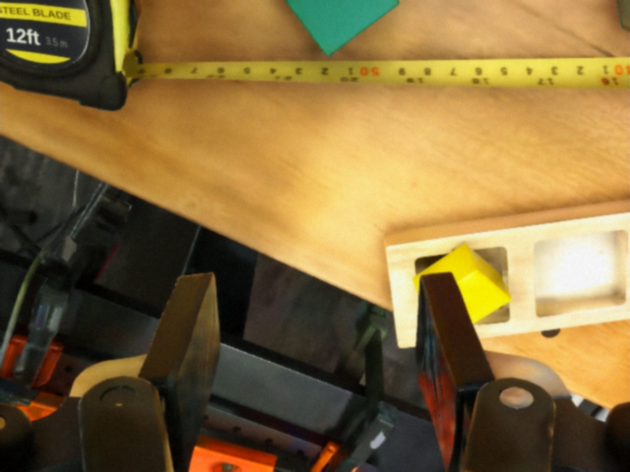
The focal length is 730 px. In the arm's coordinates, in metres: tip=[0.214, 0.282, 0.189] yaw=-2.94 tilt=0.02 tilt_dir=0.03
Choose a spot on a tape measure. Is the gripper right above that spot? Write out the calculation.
Tape measure: at (74, 66)
Going straight down, the gripper lands at: (322, 107)
Error right in the picture ≈ -0.088 m
Error up in the picture ≈ 0.024 m
Picture right, in the arm's axes = (cos(yaw), sin(yaw)) = (cos(-2.94), sin(-2.94)) = (-0.980, -0.200)
Picture up, in the arm's axes = (-sin(yaw), cos(yaw)) = (0.200, -0.980)
Move = error right * picture right + error up * picture up = -0.088 * (-0.980, -0.200) + 0.024 * (0.200, -0.980) = (0.091, -0.006) m
New position = tip + move = (0.214, 0.282) + (0.091, -0.006) = (0.305, 0.276) m
Distance to move = sqrt(0.091^2 + (-0.006)^2) = 0.091 m
Lined up (within 0.02 m)? 0.091 >= 0.02, so no
